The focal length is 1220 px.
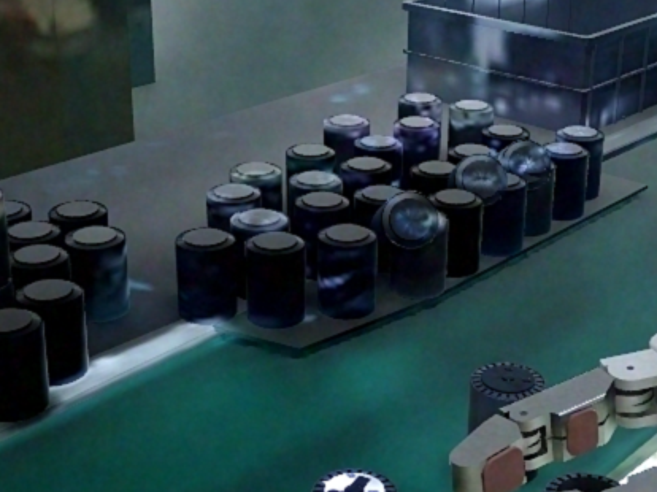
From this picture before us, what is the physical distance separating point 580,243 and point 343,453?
526 mm

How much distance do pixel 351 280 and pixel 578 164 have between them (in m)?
0.382

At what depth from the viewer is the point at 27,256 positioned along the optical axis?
1176mm

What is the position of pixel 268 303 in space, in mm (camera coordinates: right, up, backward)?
(-58, -57, -1208)

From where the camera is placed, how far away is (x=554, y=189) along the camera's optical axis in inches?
57.61

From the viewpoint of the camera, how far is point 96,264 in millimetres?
1204

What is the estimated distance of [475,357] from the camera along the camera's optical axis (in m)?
1.192

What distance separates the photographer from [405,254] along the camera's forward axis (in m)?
1.262

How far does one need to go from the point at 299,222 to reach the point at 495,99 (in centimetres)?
64.4

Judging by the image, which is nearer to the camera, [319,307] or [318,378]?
[318,378]

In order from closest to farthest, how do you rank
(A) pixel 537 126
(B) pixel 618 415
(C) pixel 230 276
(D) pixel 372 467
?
(B) pixel 618 415 → (D) pixel 372 467 → (C) pixel 230 276 → (A) pixel 537 126

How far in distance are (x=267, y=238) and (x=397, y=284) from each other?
156 millimetres

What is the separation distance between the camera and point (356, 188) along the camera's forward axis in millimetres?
1402

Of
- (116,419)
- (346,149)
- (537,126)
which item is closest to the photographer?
(116,419)

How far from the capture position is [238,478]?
1.008 m

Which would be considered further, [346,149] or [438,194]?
[346,149]

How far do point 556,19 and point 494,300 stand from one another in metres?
1.077

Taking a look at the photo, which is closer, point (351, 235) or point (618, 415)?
point (618, 415)

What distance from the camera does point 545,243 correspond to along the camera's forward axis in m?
1.446

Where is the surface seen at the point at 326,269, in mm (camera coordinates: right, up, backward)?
(-2, -23, -1224)

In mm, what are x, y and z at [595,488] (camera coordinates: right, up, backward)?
(180, -163, -829)

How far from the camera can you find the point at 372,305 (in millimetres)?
1247

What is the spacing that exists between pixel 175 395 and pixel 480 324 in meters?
0.327
